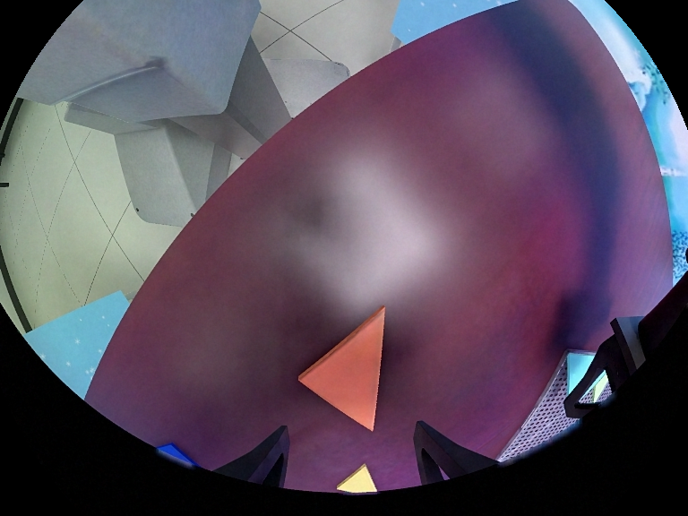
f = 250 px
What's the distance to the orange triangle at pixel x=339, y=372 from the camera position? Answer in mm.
Looks like 138 mm.

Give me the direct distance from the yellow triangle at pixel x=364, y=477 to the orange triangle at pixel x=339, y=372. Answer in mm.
About 126 mm, straight-line.

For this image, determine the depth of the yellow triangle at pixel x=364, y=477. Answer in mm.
It's about 159 mm away.

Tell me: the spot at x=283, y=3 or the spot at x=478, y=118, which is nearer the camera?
The spot at x=478, y=118, it seems.

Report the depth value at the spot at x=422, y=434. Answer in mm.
Roughly 92 mm from the viewpoint.

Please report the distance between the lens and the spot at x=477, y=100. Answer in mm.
Its depth is about 116 mm.

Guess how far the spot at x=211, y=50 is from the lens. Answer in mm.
That's 145 mm.

